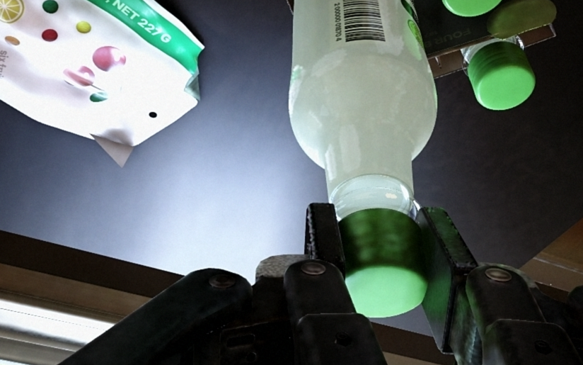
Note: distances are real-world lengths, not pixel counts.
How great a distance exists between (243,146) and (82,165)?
139mm

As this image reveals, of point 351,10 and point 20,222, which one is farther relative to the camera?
point 20,222

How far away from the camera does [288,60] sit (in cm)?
46.1

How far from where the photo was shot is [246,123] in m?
0.51

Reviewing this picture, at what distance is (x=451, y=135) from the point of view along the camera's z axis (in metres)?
0.52

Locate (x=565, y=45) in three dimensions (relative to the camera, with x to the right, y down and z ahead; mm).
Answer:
(199, -99, 454)

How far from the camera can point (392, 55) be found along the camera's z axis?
191 millimetres

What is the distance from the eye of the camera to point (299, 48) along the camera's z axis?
0.701ft

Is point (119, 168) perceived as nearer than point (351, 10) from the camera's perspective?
No

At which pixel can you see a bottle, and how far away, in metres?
[373, 127], 0.183 metres

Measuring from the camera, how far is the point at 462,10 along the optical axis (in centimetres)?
23.9

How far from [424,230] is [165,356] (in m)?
0.08

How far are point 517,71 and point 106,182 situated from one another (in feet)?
1.28

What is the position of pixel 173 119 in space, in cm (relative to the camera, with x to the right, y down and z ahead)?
(-9.3, -5.0, 49.8)

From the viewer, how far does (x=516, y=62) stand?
26.0 cm

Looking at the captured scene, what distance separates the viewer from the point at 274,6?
42.7cm

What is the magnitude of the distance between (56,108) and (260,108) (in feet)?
0.50

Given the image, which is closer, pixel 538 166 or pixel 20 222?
pixel 538 166
